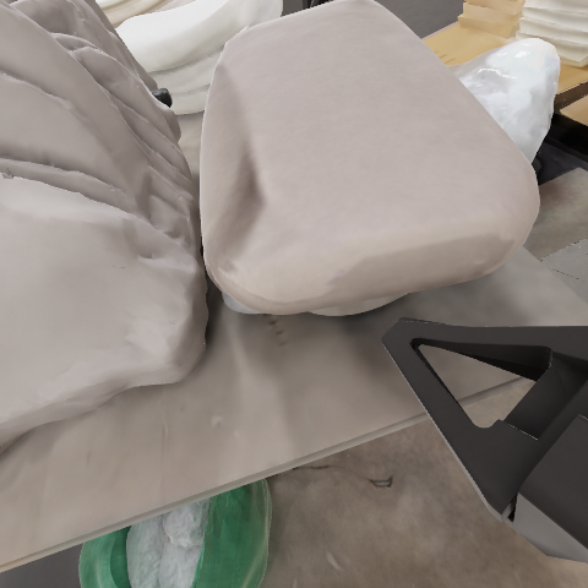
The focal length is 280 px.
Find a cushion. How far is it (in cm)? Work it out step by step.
Location: (305, 196)
Edges: (199, 178), (497, 123)
Size in pixels = sqrt((497 - 199)**2 + (178 - 123)**2) = 303 px
Physical size ~ 19.9 cm
Distance = focal length * physical size / size in pixels = 280 * 19.9 / 303 = 18.4 cm
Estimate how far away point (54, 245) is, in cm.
20.6
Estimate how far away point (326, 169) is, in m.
0.177
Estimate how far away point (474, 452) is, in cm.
8.4
